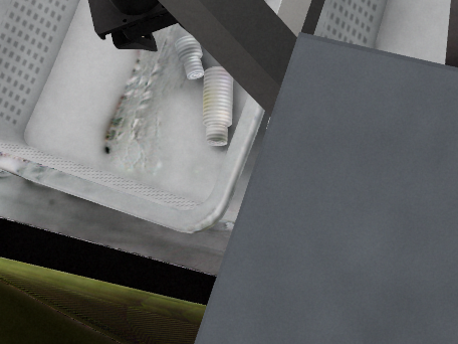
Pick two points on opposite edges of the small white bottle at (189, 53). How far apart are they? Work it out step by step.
Physical span: about 4.3 cm
Opposite edges: (184, 36), (198, 78)
Span in pixels = sqrt((198 - 184)^2 + (78 - 36)^2) = 44 px
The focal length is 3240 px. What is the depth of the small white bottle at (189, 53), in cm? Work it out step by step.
Depth = focal length * physical span / span in pixels = 3240 * 4.3 / 44 = 316.6 cm
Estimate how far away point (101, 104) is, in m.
3.21
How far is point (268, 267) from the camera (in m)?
1.95
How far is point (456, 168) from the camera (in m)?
1.93
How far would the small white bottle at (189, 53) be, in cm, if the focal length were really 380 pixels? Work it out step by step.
Depth = focal length * physical span / span in pixels = 380 * 4.3 / 44 = 37.1 cm
